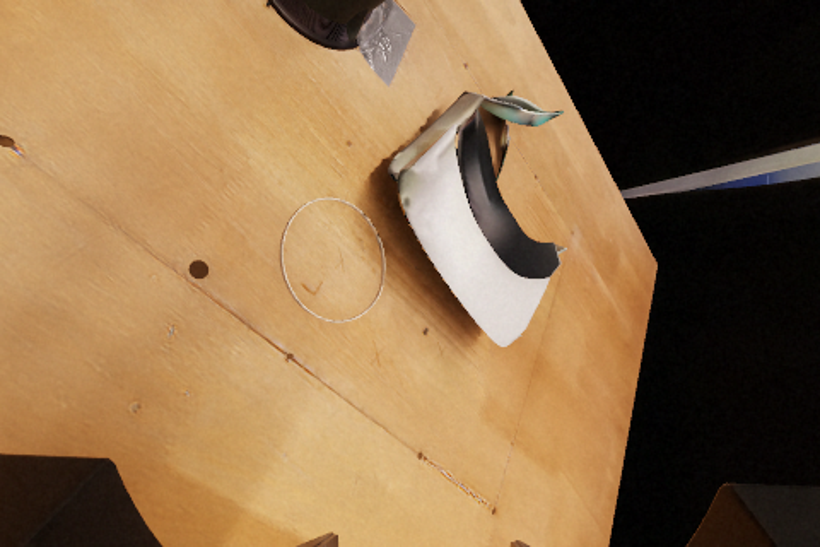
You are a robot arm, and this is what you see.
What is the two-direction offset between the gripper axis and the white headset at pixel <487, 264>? Right: 3.4 cm, then up: 1.0 cm
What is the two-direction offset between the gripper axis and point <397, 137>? Left: 3.1 cm, then up: 8.5 cm
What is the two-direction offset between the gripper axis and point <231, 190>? Left: 11.1 cm, then up: 7.0 cm
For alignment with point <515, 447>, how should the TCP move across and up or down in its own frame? Right: 6.7 cm, then down: 17.5 cm
